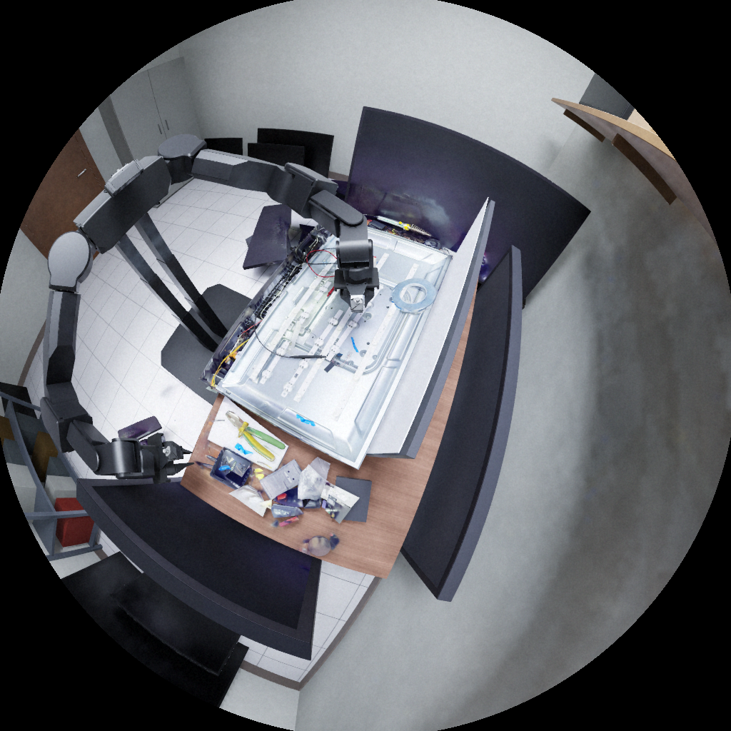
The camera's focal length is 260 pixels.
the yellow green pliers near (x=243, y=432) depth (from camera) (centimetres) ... 61.7
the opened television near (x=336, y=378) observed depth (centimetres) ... 64.9
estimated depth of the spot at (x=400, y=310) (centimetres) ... 73.3
